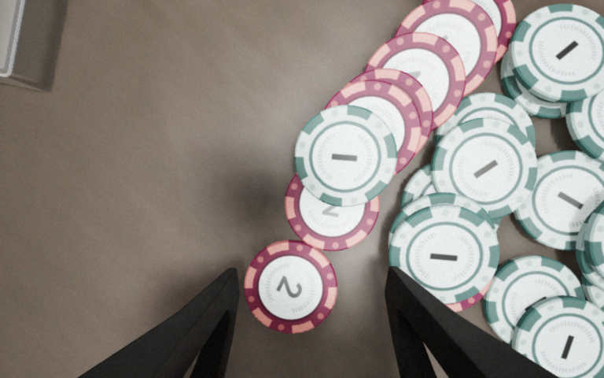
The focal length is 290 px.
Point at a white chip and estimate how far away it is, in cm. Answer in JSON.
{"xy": [350, 141], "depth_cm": 11.1}
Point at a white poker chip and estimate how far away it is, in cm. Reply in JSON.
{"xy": [537, 279], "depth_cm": 11.8}
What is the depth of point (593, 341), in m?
0.114
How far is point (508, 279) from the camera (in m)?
0.118
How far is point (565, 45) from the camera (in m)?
0.110
